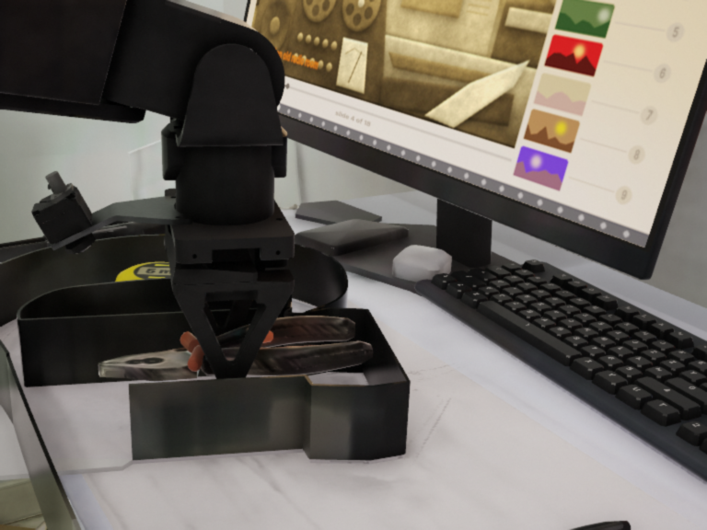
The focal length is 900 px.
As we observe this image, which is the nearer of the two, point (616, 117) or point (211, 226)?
point (211, 226)

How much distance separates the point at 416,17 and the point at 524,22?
0.379 ft

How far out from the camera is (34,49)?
1.334 ft

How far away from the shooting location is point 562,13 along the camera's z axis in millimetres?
646

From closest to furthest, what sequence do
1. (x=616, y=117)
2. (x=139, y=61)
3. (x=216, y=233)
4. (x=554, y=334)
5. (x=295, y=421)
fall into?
(x=139, y=61), (x=216, y=233), (x=295, y=421), (x=616, y=117), (x=554, y=334)

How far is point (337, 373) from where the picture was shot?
0.634 m

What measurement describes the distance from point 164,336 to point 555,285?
1.130 feet

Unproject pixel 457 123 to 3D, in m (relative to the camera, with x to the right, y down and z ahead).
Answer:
(0.083, -0.113, 0.719)

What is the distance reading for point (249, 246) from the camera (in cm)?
48.6

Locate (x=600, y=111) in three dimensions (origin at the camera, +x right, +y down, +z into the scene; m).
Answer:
(0.170, -0.106, 0.621)

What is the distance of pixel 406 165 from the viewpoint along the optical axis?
76.1 centimetres

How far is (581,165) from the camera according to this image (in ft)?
2.073

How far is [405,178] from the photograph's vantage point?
2.499 ft

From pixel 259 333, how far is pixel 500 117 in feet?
0.912

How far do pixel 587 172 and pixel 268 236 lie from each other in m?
0.256

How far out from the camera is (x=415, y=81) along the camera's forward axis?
2.476 ft

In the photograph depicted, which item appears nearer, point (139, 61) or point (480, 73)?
point (139, 61)

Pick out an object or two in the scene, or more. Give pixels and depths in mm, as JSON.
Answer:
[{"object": "black keyboard", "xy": [664, 388], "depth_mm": 596}]
